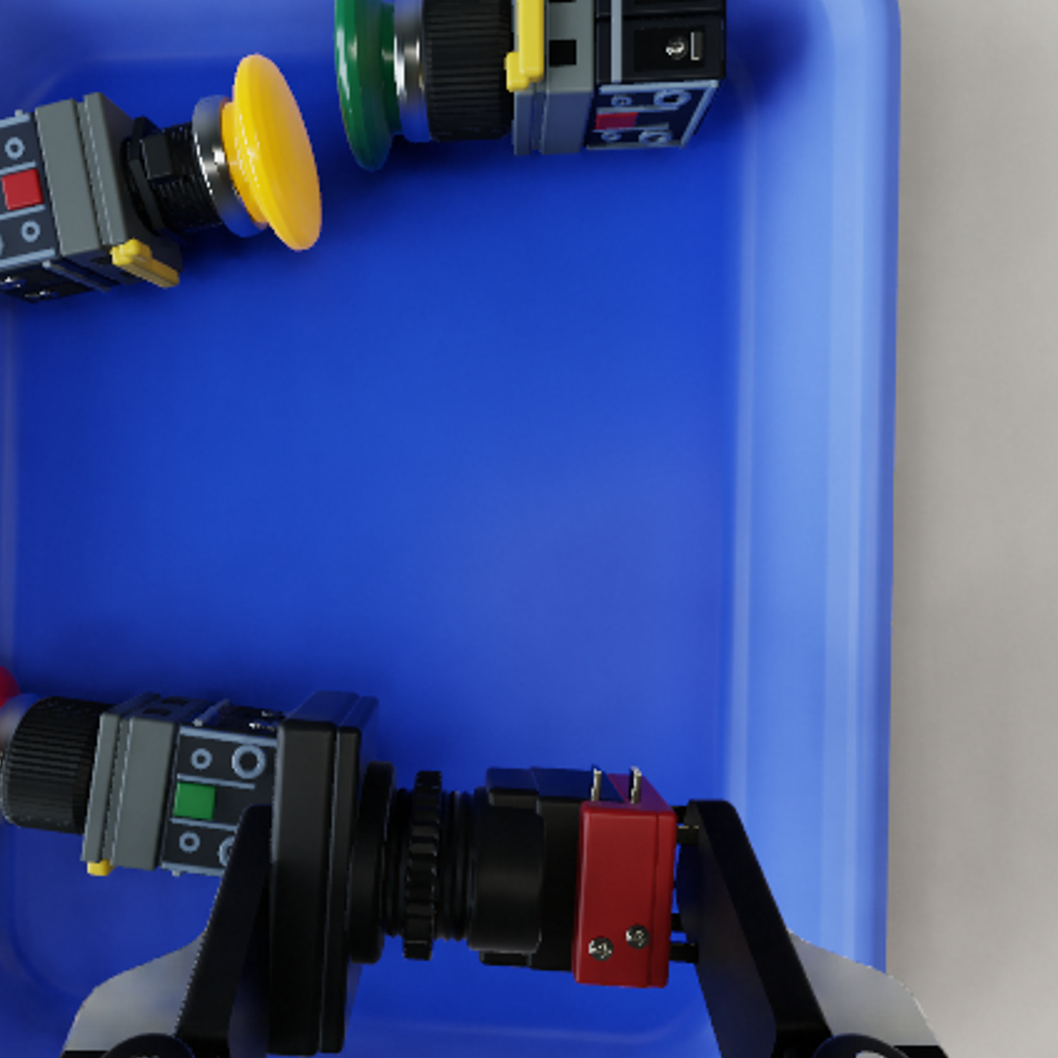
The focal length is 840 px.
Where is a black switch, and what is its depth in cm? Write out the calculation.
Pixel: (560, 909)
Endpoints: (269, 873), (673, 878)
Span in the image = √((673 − 269)² + (878 − 873)²) = 404 px
Real span ≈ 5.6 cm
Distance from the camera = focal length × real span ÷ span in the image = 840 × 5.6 ÷ 404 = 11.6 cm
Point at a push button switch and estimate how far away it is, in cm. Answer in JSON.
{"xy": [175, 759], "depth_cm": 17.6}
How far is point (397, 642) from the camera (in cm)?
20.1
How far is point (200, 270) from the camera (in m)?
0.206
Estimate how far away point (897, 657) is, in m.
0.194
